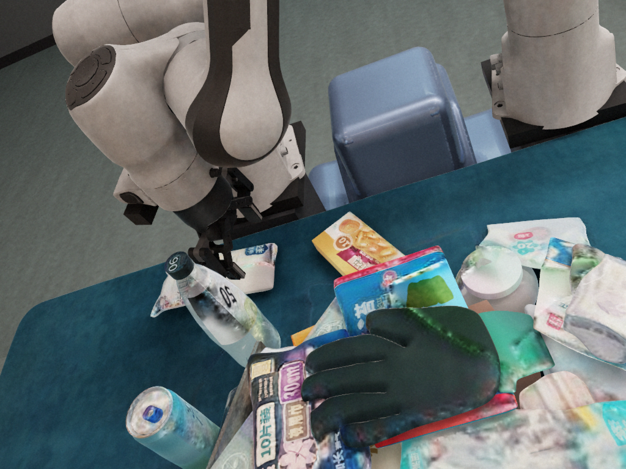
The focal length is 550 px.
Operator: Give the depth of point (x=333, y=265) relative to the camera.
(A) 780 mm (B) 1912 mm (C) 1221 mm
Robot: (A) 780 mm
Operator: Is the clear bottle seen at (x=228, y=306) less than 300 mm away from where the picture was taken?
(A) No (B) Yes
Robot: (A) No
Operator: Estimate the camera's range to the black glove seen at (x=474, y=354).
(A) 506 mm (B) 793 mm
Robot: (A) 506 mm
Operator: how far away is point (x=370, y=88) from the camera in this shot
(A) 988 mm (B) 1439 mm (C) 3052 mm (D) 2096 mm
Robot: (A) 988 mm
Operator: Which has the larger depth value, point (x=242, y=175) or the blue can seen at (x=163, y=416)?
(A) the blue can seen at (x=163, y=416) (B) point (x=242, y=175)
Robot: (B) point (x=242, y=175)
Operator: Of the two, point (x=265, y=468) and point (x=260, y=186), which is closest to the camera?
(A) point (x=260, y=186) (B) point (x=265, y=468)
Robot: (B) point (x=265, y=468)
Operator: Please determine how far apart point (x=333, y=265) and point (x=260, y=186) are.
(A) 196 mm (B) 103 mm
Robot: (A) 196 mm
